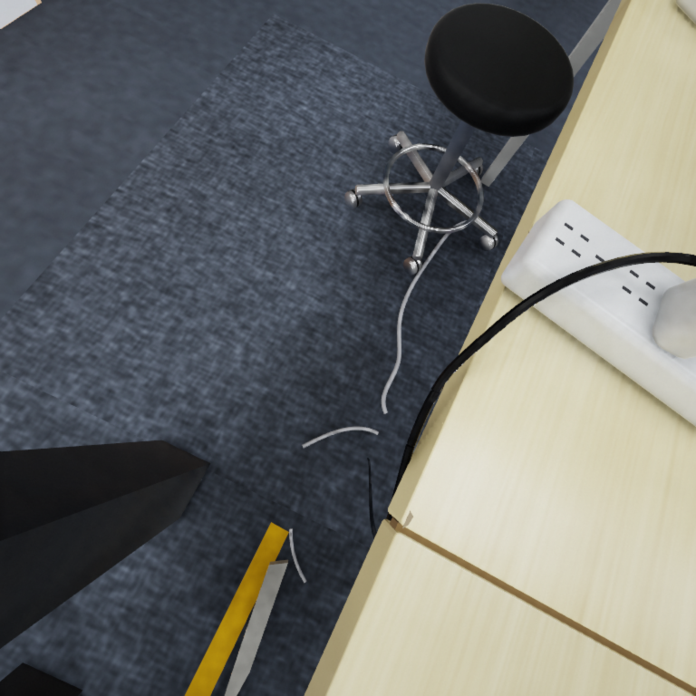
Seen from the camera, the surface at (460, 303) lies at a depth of 41 in.
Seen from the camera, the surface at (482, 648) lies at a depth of 6 in.
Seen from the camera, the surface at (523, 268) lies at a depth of 7 in.
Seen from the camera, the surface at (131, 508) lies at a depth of 18 in.
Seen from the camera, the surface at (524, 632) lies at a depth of 6 in.
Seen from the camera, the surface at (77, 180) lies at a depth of 38 in.
